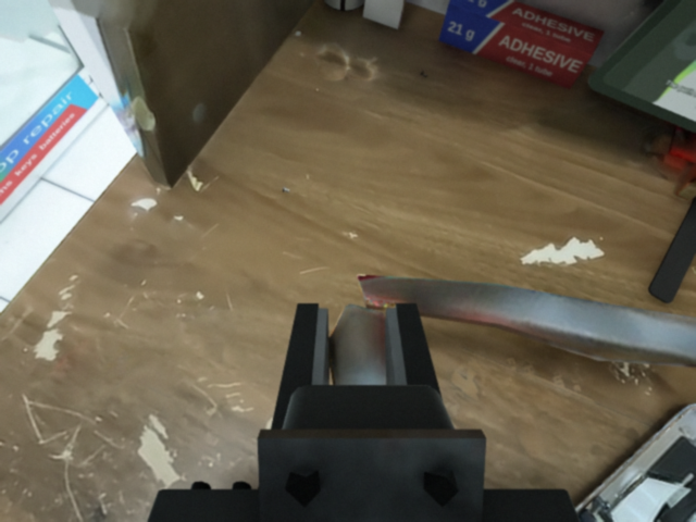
The side of the gripper that the dark strip is on is the right.
Along the gripper's pointing direction, the dark strip lies ahead of the fingertips by 109 millimeters.
